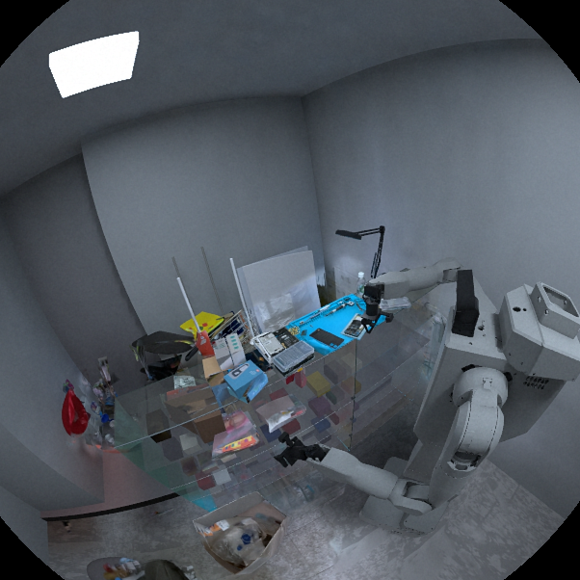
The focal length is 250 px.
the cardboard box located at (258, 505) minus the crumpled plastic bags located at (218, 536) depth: 36.1 cm
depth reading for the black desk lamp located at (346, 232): 110.9 cm
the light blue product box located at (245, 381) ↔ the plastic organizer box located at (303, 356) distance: 27.1 cm
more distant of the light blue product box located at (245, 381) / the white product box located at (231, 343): the white product box
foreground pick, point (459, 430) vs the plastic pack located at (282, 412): point (459, 430)
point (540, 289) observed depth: 38.4 cm
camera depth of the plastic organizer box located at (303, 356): 101.8 cm
